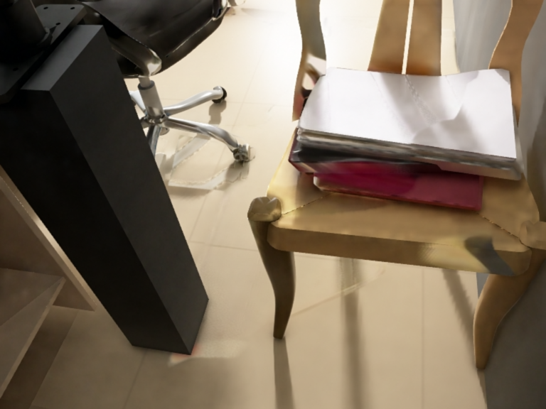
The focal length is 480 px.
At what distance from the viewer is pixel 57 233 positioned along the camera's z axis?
0.760 metres

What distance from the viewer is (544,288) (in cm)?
68.2

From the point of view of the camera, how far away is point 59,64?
55.9 centimetres

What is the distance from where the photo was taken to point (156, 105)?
1.404 m

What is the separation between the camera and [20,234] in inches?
36.54

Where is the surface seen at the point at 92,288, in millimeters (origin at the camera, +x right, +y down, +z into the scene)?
(-335, 157, 887)

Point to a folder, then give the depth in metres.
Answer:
(350, 162), 0.758 metres

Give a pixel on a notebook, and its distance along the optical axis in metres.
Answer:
(510, 171), 0.704 metres

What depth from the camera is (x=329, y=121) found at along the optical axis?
2.568 feet

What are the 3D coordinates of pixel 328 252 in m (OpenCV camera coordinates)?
(0.088, 0.076, 0.759)

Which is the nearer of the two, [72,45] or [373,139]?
[72,45]

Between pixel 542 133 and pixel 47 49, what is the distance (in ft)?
2.361

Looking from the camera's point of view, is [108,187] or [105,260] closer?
[108,187]

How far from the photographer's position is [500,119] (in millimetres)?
741

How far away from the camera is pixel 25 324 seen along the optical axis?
37.81 inches

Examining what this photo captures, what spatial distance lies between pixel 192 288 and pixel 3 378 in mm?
383

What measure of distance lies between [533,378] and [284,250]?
41.1 cm

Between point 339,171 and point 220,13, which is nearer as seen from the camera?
point 339,171

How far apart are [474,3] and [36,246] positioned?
1387 millimetres
